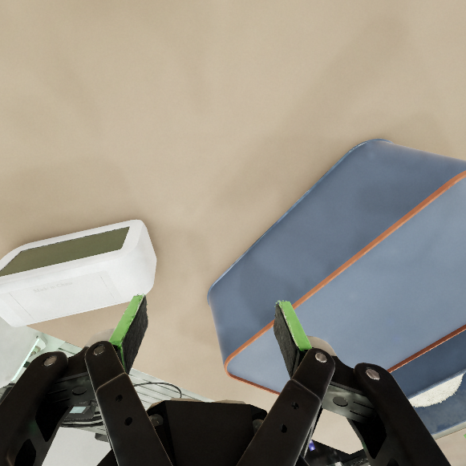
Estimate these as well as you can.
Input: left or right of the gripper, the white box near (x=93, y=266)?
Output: left
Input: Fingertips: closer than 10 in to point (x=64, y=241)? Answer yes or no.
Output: yes
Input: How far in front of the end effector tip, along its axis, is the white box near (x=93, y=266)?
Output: 0.014 m
